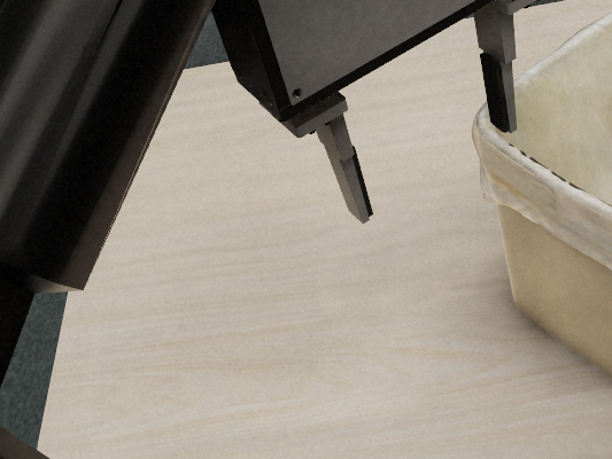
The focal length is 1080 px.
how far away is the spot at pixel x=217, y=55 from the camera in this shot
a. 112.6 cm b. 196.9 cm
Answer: b. 196.9 cm
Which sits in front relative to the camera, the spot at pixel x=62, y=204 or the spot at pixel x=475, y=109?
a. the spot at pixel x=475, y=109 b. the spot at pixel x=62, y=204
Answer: b. the spot at pixel x=62, y=204
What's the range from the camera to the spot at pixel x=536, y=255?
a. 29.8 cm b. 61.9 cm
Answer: b. 61.9 cm
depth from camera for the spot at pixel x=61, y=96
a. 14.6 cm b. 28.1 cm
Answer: b. 28.1 cm
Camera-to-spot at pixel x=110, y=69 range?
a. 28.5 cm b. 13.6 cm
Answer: a. 28.5 cm
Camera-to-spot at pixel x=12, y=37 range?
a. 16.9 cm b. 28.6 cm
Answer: b. 28.6 cm
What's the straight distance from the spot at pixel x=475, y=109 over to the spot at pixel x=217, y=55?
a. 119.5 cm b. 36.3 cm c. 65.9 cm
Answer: a. 119.5 cm
